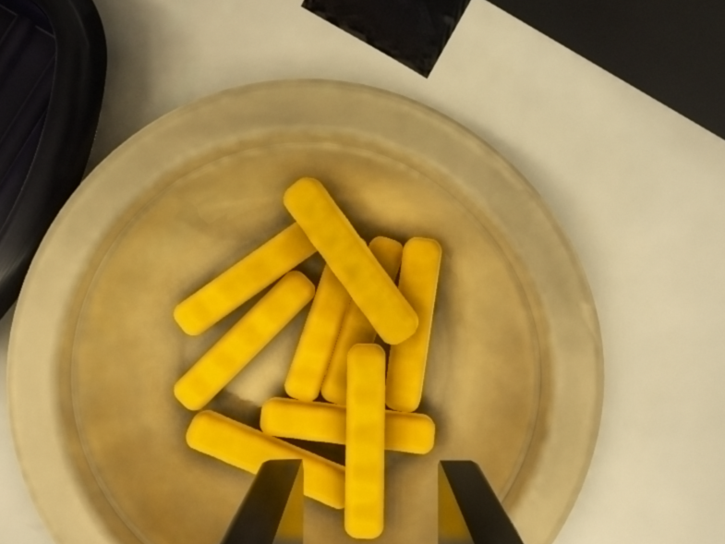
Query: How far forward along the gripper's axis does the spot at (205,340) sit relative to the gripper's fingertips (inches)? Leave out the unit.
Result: 3.1
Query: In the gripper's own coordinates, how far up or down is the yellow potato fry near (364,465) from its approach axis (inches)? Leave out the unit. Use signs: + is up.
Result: -0.4
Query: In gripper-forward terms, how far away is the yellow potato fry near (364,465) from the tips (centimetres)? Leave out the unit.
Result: 5.3
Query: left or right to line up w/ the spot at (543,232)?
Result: right
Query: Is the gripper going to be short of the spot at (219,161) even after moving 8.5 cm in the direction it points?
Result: no
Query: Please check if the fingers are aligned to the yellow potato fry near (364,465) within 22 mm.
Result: yes
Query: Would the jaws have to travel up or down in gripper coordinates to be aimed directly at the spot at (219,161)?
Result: up
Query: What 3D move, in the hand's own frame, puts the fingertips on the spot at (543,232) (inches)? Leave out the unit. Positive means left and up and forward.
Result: [-1.9, 2.2, 1.7]
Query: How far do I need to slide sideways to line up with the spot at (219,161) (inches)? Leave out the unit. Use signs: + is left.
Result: 1.6
